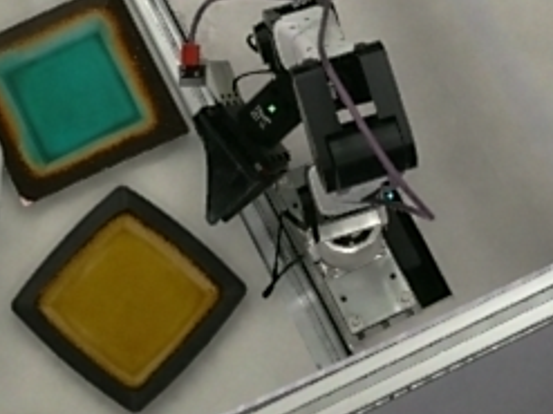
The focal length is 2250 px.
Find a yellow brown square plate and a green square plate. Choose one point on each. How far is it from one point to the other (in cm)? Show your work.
Yellow brown square plate: at (124, 276), depth: about 252.7 cm
Green square plate: at (72, 117), depth: about 258.6 cm
Offset in the image plane: about 19.1 cm
Depth offset = 258.6 - 252.7 = 5.9 cm
Distance = sqrt(offset in the image plane^2 + depth offset^2) = sqrt(19.1^2 + 5.9^2) = 20.0 cm
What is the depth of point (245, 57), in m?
2.60
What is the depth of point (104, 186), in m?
2.57
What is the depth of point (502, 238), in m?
2.51
